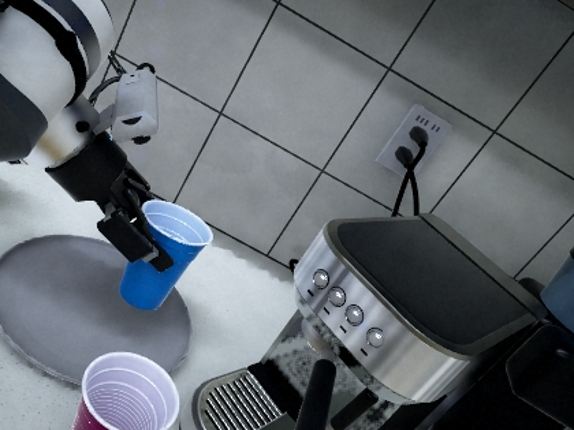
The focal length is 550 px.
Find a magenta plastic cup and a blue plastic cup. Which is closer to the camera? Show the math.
Magenta plastic cup: pixel (134, 400), depth ≈ 54.0 cm
Blue plastic cup: pixel (185, 225), depth ≈ 69.0 cm
Depths: 54.0 < 69.0
Answer: magenta plastic cup
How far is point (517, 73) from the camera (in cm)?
84.9
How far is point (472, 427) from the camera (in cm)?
83.1
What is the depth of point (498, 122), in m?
0.885
